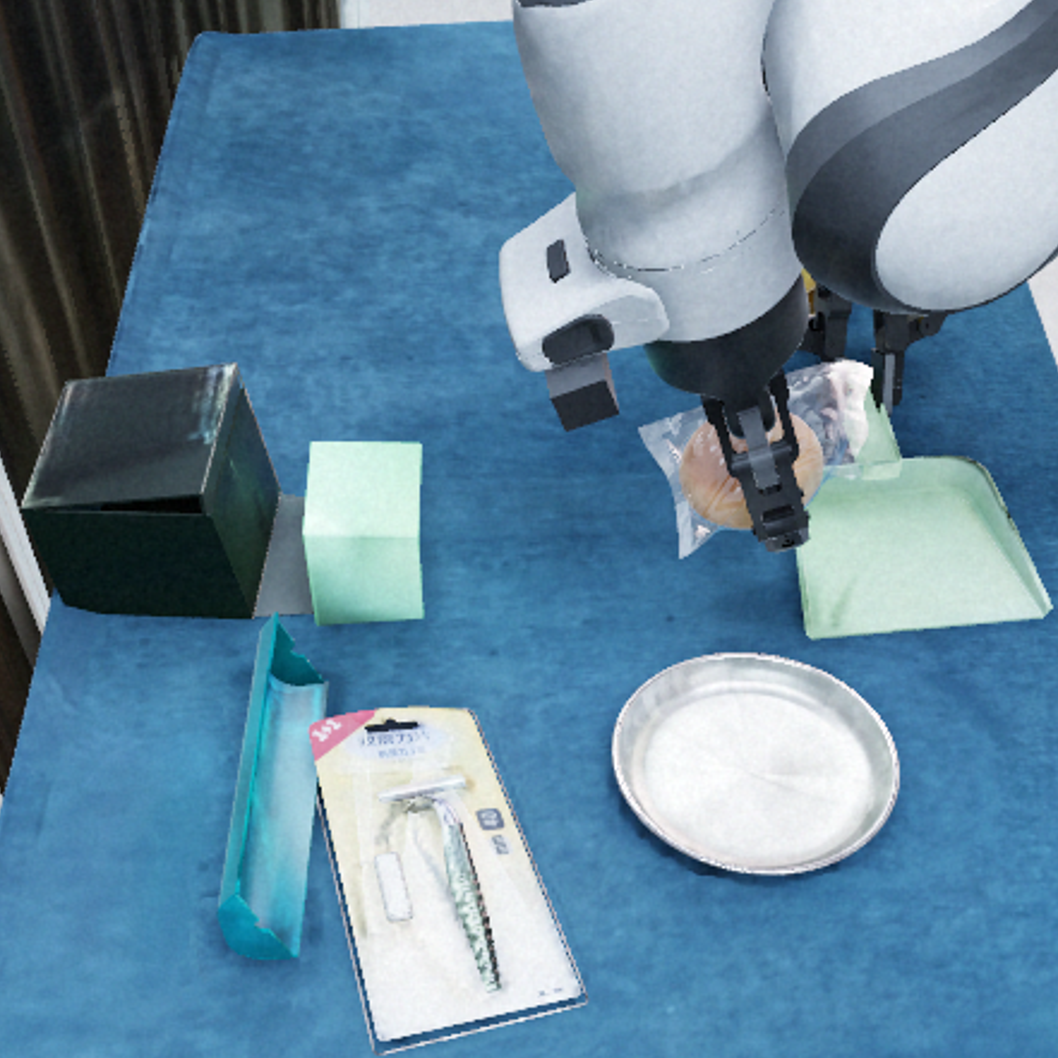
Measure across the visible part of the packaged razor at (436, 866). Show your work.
Real size ~ 9.4 cm
Opposite edges: (343, 889), (527, 844)
Size in pixels = sqrt((527 - 343)**2 + (889 - 844)**2) = 189 px
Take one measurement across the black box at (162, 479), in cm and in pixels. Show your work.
Real size ~ 13.7 cm
Opposite edges: (155, 372), (171, 616)
Size in pixels = sqrt((171 - 155)**2 + (616 - 372)**2) = 245 px
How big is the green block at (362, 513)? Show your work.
Real size ~ 9.9 cm
Opposite edges: (362, 441), (362, 623)
Size in pixels = 623 - 441 = 182 px
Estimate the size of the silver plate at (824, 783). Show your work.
Real size ~ 13.9 cm
Opposite edges: (611, 764), (899, 764)
Size in pixels = 899 - 611 = 288 px
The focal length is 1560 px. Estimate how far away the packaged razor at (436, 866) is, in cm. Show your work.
Depth = focal length * real size / size in pixels = 1560 * 9.4 / 189 = 77.6 cm
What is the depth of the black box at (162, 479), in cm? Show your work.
Depth = focal length * real size / size in pixels = 1560 * 13.7 / 245 = 87.2 cm
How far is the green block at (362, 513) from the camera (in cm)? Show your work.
Depth = focal length * real size / size in pixels = 1560 * 9.9 / 182 = 84.9 cm
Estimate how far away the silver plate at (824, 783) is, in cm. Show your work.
Depth = focal length * real size / size in pixels = 1560 * 13.9 / 288 = 75.3 cm
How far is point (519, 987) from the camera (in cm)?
71.3
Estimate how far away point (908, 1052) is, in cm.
68.7
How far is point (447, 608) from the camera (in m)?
0.87
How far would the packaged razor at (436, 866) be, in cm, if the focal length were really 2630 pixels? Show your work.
Depth = focal length * real size / size in pixels = 2630 * 9.4 / 189 = 130.8 cm
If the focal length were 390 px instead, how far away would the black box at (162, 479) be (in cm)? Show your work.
Depth = focal length * real size / size in pixels = 390 * 13.7 / 245 = 21.8 cm
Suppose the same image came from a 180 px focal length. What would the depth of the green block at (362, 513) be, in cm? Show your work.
Depth = focal length * real size / size in pixels = 180 * 9.9 / 182 = 9.8 cm
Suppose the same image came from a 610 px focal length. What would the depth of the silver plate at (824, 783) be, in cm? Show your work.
Depth = focal length * real size / size in pixels = 610 * 13.9 / 288 = 29.4 cm
